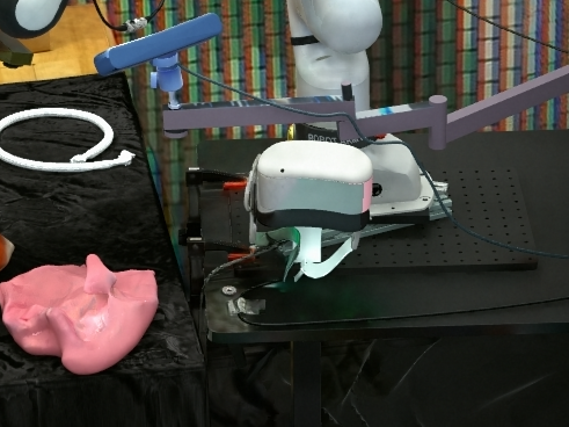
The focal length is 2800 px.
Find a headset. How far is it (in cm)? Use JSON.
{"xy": [335, 180], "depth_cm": 403.0}
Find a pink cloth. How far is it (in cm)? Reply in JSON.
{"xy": [85, 326], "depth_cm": 390.9}
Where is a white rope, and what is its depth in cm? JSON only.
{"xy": [125, 160], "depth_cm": 439.4}
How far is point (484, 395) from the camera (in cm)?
541.1
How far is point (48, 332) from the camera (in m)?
3.91
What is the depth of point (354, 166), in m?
4.04
